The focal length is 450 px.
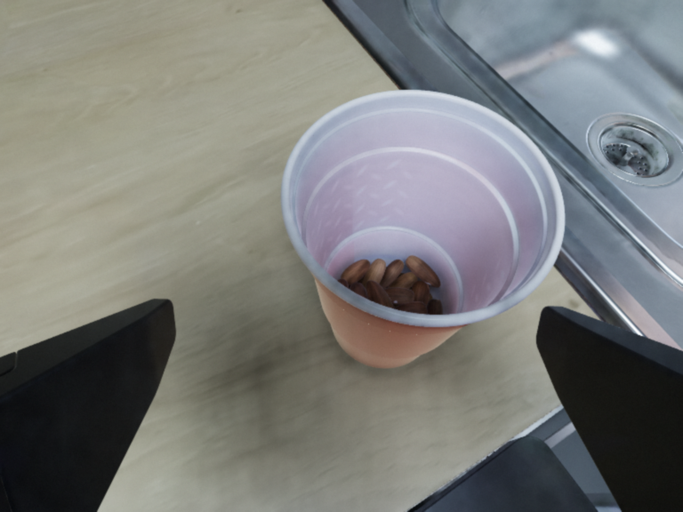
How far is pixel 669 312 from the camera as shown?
0.276 m

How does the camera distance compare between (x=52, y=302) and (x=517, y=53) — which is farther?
(x=517, y=53)

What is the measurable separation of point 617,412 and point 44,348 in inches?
3.87

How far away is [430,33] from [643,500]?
0.397 meters

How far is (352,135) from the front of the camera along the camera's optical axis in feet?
0.593

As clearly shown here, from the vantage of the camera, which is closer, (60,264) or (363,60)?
(60,264)

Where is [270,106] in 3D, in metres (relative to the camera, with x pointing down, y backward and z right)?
(-0.113, -0.338, -0.053)

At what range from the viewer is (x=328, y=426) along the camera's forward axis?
232 mm

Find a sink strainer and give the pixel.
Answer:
(637,158)

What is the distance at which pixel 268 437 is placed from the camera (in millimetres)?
229

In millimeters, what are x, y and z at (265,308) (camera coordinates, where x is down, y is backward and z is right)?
(30, -262, -44)

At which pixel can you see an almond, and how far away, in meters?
(431,279), 0.240 meters

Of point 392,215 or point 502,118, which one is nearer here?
point 502,118

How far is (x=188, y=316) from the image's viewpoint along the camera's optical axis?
25.8cm

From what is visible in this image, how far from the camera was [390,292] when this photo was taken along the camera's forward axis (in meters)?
0.239

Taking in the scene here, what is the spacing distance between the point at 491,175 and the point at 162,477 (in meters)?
0.208

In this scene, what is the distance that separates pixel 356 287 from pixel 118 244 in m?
0.152

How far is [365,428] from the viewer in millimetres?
232

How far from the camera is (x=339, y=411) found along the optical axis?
9.30 inches
